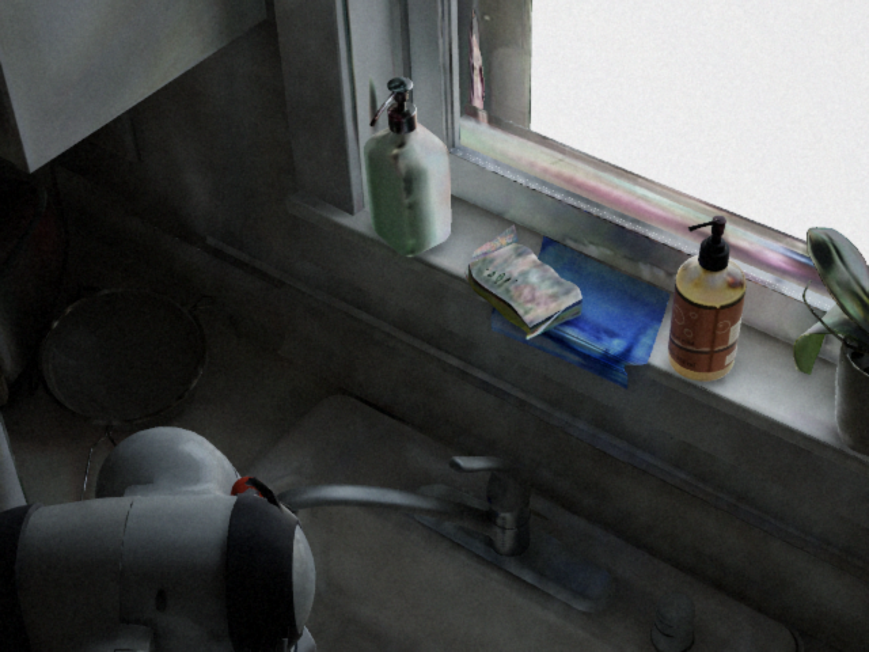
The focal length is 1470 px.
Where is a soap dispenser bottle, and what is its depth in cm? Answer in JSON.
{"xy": [417, 220], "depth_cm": 153.1}
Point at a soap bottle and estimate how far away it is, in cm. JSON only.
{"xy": [723, 291], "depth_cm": 134.7}
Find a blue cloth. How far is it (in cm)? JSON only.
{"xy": [618, 315], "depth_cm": 149.3}
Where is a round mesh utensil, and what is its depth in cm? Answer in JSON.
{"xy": [140, 342], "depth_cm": 183.7}
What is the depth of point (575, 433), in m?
1.611
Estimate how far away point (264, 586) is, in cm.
88.3
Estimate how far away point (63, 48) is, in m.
1.335
